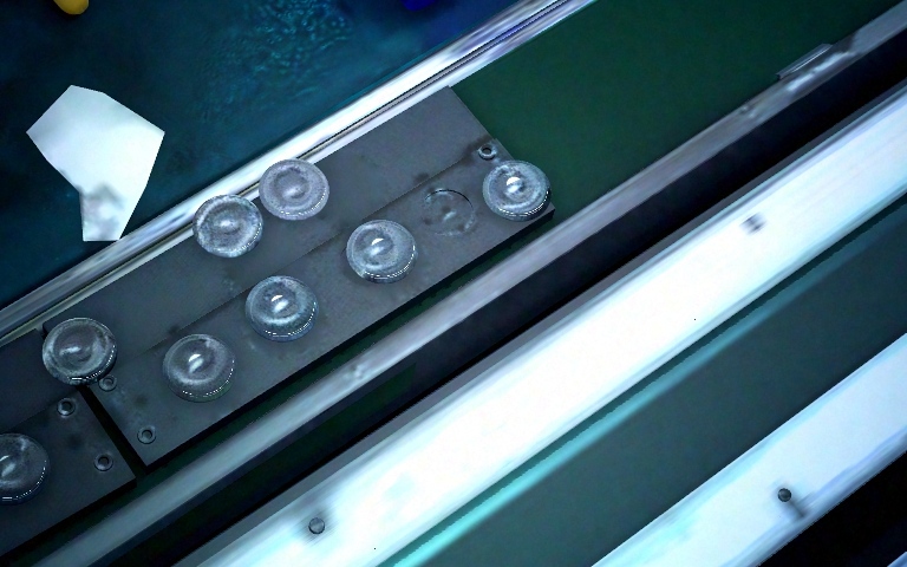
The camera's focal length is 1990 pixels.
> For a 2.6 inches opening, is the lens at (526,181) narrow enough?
yes
